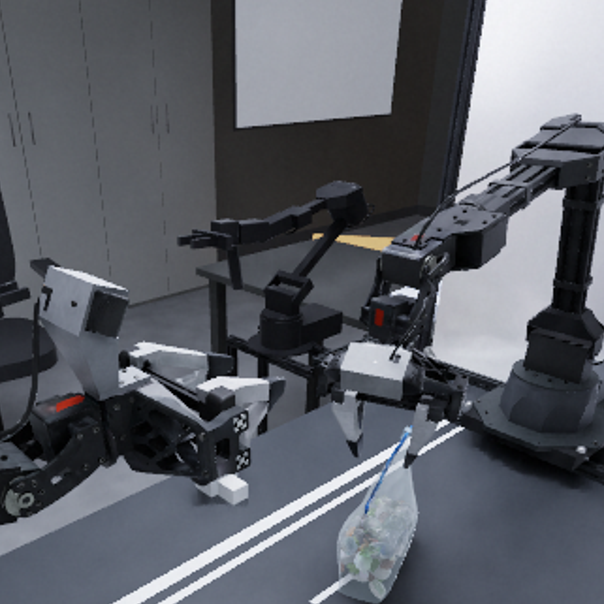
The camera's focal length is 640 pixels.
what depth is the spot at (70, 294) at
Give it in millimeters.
approximately 389 mm
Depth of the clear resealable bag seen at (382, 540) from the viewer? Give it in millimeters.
approximately 672 mm
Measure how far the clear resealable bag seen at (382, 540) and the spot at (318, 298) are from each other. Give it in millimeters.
approximately 1223 mm
